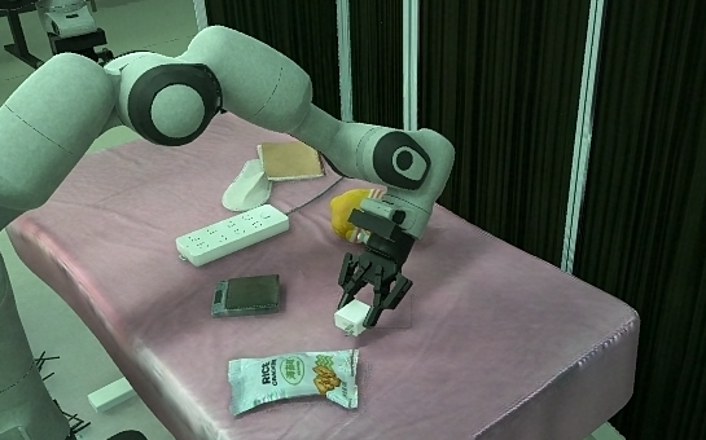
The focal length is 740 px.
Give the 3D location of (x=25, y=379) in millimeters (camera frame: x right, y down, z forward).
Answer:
(-447, 218, 1018)

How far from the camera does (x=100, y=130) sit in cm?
95.7

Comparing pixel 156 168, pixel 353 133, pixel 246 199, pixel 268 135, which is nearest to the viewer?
pixel 353 133

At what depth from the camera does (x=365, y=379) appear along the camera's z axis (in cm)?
118.4

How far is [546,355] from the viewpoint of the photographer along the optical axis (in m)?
1.212

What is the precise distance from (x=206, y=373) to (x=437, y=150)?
531 mm

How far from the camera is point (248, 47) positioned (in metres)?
1.004

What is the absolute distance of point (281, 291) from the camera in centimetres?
141.0

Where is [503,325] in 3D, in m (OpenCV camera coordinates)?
(0.263, 0.185, 1.286)

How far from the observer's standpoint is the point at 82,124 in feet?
3.011

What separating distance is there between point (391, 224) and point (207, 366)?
0.389m

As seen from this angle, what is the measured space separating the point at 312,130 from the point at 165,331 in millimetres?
452

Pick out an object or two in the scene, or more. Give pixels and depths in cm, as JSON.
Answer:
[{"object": "brown notebook", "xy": [279, 154], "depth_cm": 193.1}, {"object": "white snack bag", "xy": [332, 382], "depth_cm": 115.1}, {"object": "digital kitchen scale", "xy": [245, 294], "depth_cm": 137.5}, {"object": "white power adapter", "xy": [351, 321], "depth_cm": 122.0}, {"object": "white power strip", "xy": [206, 250], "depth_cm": 149.9}]

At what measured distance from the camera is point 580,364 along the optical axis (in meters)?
1.195

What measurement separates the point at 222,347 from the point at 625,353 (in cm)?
70.0

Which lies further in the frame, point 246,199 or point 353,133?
point 246,199

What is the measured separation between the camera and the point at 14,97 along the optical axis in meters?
0.906

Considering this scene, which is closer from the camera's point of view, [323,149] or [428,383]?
[428,383]
